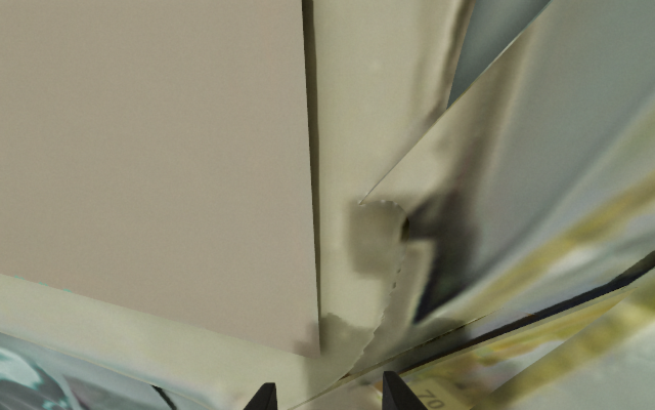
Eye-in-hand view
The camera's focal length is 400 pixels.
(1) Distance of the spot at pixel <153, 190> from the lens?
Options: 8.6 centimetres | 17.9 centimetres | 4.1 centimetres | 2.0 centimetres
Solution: 17.9 centimetres
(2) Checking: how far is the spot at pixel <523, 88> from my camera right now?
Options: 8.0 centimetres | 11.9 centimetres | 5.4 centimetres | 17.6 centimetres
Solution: 11.9 centimetres
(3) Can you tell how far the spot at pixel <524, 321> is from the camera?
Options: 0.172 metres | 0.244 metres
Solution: 0.172 metres
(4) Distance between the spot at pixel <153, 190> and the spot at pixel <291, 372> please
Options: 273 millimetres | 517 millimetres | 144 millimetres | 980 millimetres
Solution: 144 millimetres
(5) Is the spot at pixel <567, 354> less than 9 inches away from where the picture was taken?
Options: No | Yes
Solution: Yes
